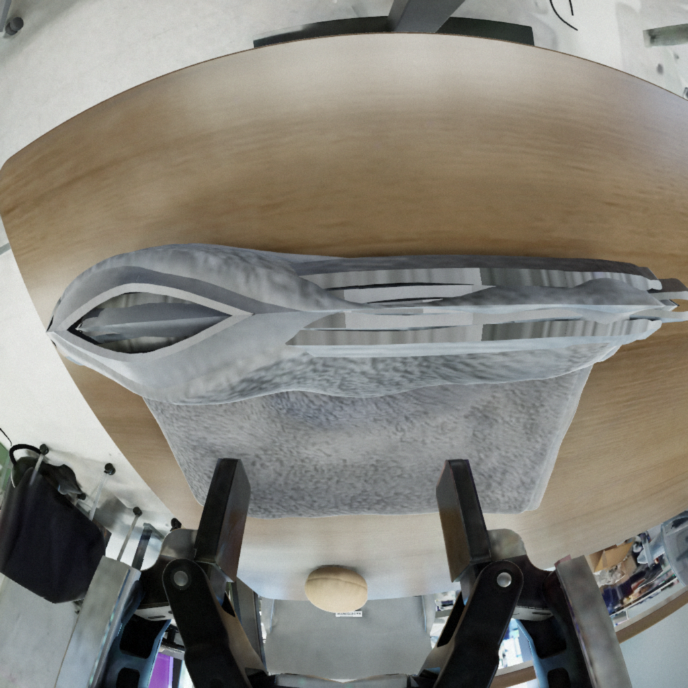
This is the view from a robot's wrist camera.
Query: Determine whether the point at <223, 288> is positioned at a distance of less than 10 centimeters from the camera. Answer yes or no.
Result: yes
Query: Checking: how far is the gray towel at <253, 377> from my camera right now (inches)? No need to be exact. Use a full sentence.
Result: The gray towel at <253, 377> appears at a camera distance of 3 inches.
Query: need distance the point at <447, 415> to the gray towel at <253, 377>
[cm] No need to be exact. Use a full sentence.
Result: Between the point at <447, 415> and the gray towel at <253, 377>, the distance is 7 centimeters.
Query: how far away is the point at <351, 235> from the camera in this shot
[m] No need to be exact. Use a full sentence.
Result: Seen from the camera, the point at <351, 235> lies at a depth of 0.10 meters.
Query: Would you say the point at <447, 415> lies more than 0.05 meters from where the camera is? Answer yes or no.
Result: yes
